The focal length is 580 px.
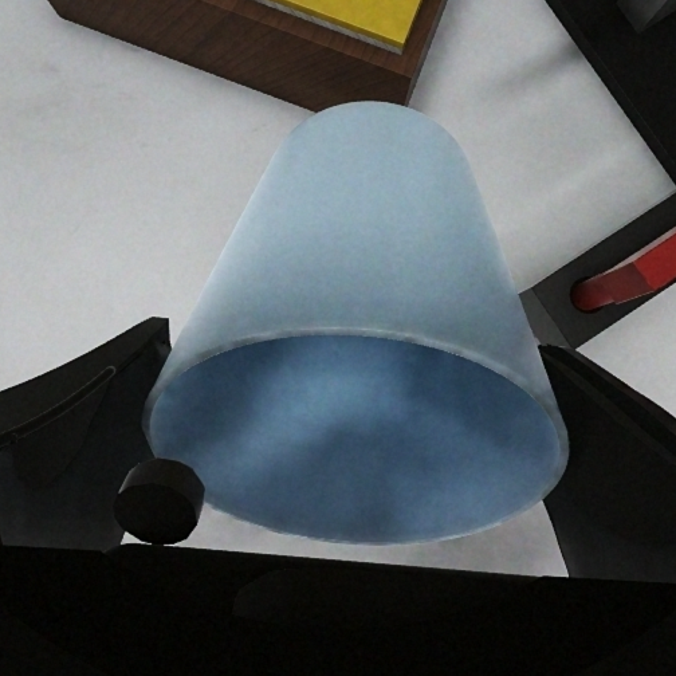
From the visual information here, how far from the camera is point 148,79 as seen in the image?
211 millimetres

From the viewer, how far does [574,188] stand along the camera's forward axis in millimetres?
210

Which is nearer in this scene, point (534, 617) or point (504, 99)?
point (534, 617)

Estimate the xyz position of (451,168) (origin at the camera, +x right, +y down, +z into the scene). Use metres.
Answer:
(0.024, -0.036, 0.122)

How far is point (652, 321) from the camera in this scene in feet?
0.68

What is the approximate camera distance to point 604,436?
9.0cm

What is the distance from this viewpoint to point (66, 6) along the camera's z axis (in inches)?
7.89

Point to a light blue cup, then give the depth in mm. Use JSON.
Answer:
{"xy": [372, 381], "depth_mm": 156}

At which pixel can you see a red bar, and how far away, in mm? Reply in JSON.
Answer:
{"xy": [617, 280], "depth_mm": 154}

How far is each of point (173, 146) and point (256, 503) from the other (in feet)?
0.45

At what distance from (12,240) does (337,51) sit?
130 millimetres

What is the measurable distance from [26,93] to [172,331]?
103mm

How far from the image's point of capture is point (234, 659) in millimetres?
16

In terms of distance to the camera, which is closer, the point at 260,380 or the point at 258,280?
the point at 258,280

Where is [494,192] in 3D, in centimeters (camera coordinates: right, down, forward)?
(5.6, -5.3, 20.9)

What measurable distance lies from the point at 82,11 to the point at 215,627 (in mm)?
236

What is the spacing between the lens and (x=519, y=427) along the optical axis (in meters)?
0.12

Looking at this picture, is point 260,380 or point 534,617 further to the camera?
point 260,380

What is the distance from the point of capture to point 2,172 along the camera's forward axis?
0.21 metres
